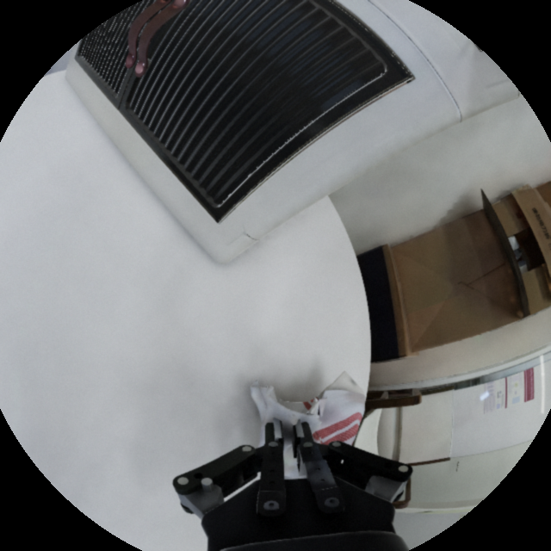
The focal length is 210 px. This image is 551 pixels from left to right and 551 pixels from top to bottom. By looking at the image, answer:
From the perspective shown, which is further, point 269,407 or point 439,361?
point 439,361

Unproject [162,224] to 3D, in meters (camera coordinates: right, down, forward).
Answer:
(-0.125, -0.057, 0.205)

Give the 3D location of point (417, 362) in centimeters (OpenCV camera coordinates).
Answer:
(81.2, 49.6, 94.8)

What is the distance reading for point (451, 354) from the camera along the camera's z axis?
2.649 ft

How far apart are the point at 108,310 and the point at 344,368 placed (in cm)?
38.1

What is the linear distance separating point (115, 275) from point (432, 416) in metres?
1.35

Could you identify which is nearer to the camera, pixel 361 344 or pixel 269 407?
pixel 269 407

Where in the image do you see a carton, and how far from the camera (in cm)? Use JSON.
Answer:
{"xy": [445, 286], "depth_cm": 71.6}

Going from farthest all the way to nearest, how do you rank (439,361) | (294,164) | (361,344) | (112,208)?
(439,361) → (361,344) → (112,208) → (294,164)

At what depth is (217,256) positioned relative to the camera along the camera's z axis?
0.23m

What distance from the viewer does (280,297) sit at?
0.30 meters

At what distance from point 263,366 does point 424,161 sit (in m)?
0.80

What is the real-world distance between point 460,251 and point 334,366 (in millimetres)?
843

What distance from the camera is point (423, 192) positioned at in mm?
663

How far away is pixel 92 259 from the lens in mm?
142

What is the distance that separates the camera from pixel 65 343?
10.4cm

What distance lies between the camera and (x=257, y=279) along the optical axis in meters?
0.28

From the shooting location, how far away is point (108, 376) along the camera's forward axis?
123 mm
